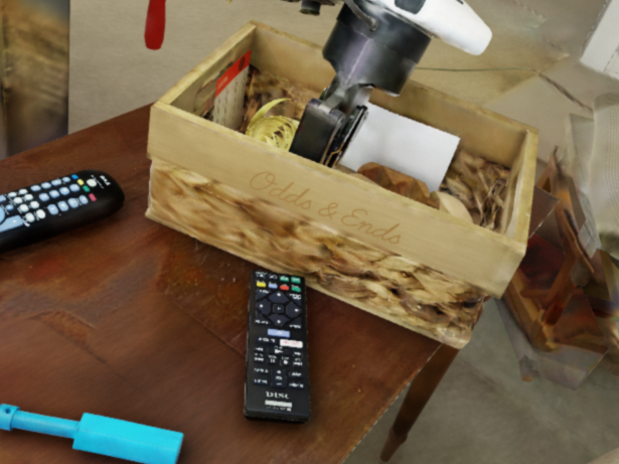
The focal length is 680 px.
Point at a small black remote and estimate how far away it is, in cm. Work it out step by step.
Position in the image: (285, 301)
Edges: (246, 346), (307, 348)
Size in the image = √((307 − 246)² + (348 − 346)²) = 61 px
True size ≈ 4.5 cm
Distance = focal length × true size ÷ size in the image = 680 × 4.5 ÷ 61 = 50.2 cm
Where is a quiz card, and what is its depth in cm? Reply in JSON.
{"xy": [228, 106], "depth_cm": 65.8}
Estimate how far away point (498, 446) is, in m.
1.19
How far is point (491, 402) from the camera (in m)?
1.26
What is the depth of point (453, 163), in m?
0.67
